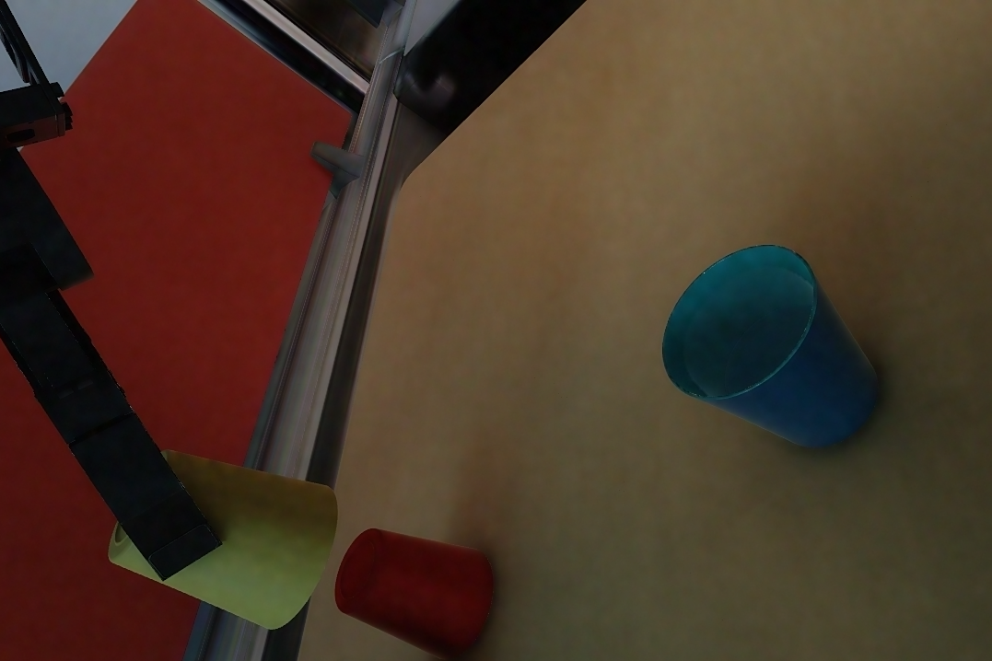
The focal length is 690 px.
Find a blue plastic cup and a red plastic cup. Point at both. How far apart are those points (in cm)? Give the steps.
Blue plastic cup: pixel (783, 324), depth ≈ 33.7 cm
Red plastic cup: pixel (402, 578), depth ≈ 43.2 cm
Gap across the image ≈ 25.4 cm
Depth gap = 43.2 - 33.7 = 9.5 cm
Distance = √(gap across the image² + depth gap²) = √(25.4² + 9.5²) = 27.1 cm
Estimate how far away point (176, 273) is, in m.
0.767
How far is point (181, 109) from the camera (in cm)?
87.5
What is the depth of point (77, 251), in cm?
26.7
